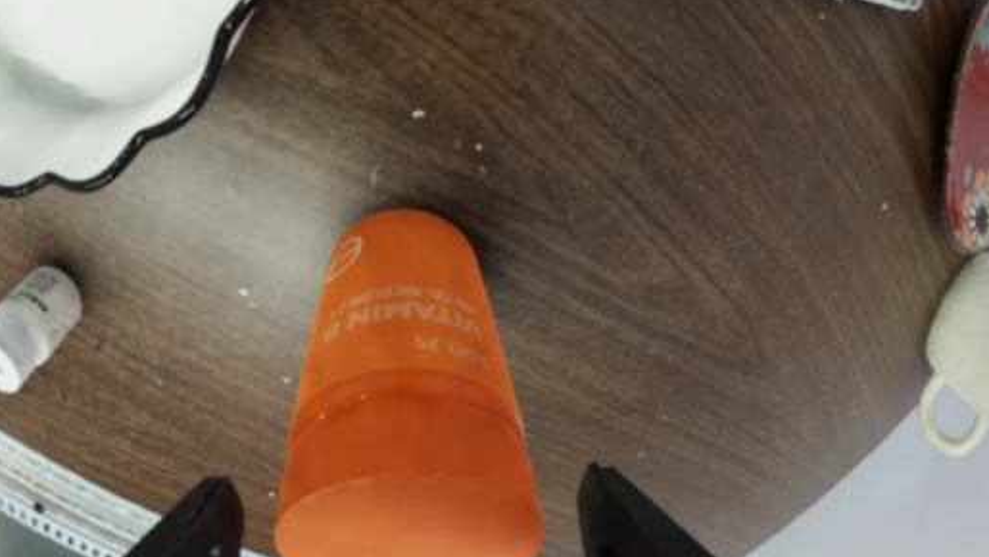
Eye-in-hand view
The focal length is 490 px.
I need to move sideways to line up with the white cup at x=970, y=317, and the move is 35.2 cm to the right.
Measured from the camera, the white cup at x=970, y=317 is 17.2 cm away.
Comparing distances from the fingertips to the orange bottle at x=436, y=339 and to the red floral dish at x=968, y=208, the shorter one belongs to the orange bottle.
The gap from the gripper tips to the spot at x=196, y=310 is around 12.5 cm.
The side offset from the fingertips to the spot at x=144, y=25 works out to 7.8 cm to the left.
The forward distance from the fingertips along the gripper's pointing direction to the spot at x=144, y=25 is 8.6 cm.
